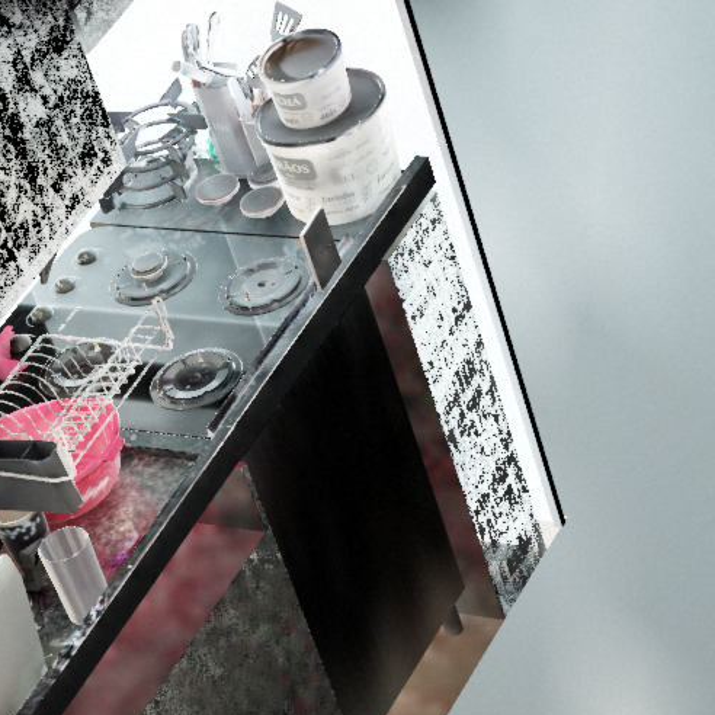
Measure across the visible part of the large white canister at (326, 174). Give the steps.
Actual size ≈ 20.8 cm
Edges: (282, 190), (396, 150)
Size in pixels = sqrt((396 - 282)^2 + (190 - 150)^2) = 121 px
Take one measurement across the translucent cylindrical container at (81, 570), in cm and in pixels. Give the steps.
Actual size ≈ 7.7 cm
Edges: (53, 584), (98, 562)
Size in pixels = sqrt((98 - 53)^2 + (584 - 562)^2) = 50 px
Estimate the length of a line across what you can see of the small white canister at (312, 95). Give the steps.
Actual size ≈ 13.1 cm
Edges: (277, 112), (347, 80)
Size in pixels = sqrt((347 - 277)^2 + (112 - 80)^2) = 77 px
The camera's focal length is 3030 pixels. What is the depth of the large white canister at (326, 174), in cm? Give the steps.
Distance = focal length * actual size / size in pixels = 3030 * 20.8 / 121 = 520.9 cm
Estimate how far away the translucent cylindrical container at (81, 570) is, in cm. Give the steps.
Distance = focal length * actual size / size in pixels = 3030 * 7.7 / 50 = 466.6 cm
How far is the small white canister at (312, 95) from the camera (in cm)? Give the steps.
Distance = focal length * actual size / size in pixels = 3030 * 13.1 / 77 = 515.5 cm
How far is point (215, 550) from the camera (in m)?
4.98
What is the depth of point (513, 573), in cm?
581.2
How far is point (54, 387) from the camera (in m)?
5.14
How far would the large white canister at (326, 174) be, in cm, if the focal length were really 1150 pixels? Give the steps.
Distance = focal length * actual size / size in pixels = 1150 * 20.8 / 121 = 197.7 cm
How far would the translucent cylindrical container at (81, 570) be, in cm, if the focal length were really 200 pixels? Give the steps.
Distance = focal length * actual size / size in pixels = 200 * 7.7 / 50 = 30.8 cm
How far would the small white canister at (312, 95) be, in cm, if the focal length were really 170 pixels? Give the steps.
Distance = focal length * actual size / size in pixels = 170 * 13.1 / 77 = 28.9 cm
